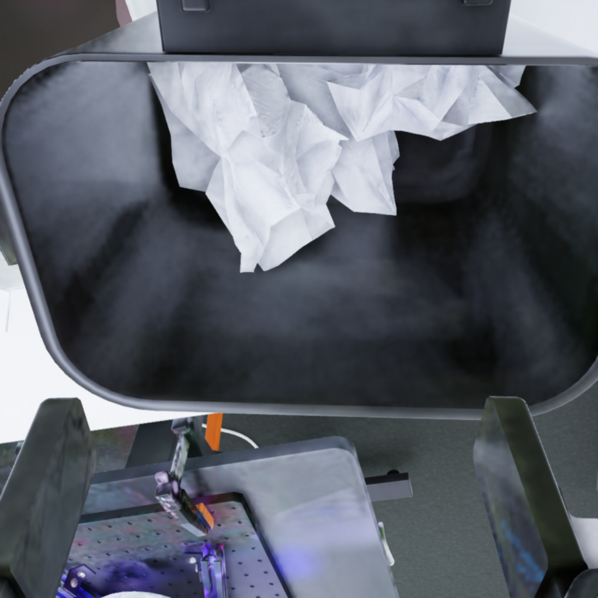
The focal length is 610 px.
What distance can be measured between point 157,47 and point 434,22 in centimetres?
6.9

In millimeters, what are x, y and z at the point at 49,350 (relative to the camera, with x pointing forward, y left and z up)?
(204, 84, -17)

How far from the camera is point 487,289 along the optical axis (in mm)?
264

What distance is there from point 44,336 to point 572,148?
19.2cm

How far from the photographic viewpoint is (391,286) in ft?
0.886

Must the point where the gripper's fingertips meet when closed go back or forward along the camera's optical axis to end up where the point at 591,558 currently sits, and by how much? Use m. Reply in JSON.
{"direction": "back", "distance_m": 0.043}

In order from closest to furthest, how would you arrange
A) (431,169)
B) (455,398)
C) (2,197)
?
(2,197) < (455,398) < (431,169)

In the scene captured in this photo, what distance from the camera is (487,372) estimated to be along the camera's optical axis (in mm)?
227

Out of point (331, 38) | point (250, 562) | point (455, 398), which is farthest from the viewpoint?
point (250, 562)

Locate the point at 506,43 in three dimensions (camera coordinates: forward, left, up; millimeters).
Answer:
(164, -56, 69)

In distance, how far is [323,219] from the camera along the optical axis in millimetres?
287

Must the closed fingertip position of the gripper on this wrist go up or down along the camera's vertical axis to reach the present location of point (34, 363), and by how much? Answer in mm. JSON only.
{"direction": "down", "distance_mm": 26}

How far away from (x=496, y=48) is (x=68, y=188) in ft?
0.457

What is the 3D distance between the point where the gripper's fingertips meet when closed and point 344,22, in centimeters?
8.7

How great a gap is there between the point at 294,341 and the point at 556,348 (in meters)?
0.097

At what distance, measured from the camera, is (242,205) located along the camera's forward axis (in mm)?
256

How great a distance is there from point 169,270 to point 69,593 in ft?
2.124

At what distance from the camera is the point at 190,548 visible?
729mm

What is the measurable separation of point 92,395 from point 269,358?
10.28 inches

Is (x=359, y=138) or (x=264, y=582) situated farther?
(x=264, y=582)

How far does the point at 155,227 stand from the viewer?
0.285 meters

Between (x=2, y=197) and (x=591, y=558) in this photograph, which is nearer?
(x=591, y=558)

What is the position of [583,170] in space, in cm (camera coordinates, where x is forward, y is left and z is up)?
(20.5, -9.6, 4.3)

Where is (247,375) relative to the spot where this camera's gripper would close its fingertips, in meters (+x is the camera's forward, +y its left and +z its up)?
(0.084, 0.016, -0.008)

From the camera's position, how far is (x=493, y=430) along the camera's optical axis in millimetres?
122

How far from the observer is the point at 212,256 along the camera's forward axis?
28.8 cm

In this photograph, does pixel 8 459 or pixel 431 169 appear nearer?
pixel 431 169
